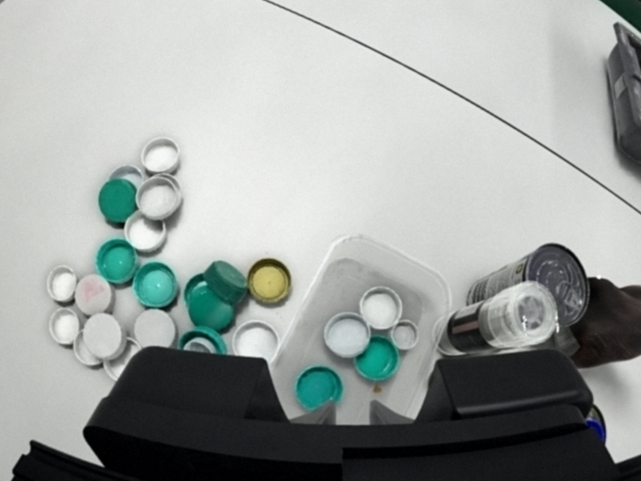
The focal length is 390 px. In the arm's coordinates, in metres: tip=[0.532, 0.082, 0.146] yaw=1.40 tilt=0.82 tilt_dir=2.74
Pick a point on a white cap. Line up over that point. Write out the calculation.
White cap: pixel (374, 311)
Spot straight below the gripper: (300, 387)
Offset right in the image ≈ 0.067 m
Offset up in the image ≈ 0.074 m
Image right, in the arm's axes = (cos(yaw), sin(yaw)) = (cos(1.40), sin(1.40)) = (0.170, 0.985)
Image up, in the arm's axes = (-sin(yaw), cos(yaw)) = (-0.985, 0.170)
Move = offset right * image right + offset up * image up = 0.067 * (0.170, 0.985) + 0.074 * (-0.985, 0.170) = (-0.061, 0.079) m
Target = tip + move = (0.532, 0.082) + (-0.061, 0.079) = (0.471, 0.161) m
Distance to move = sqrt((-0.061)^2 + 0.079^2) = 0.100 m
Lined up before the move (within 0.02 m)? 0.100 >= 0.02, so no
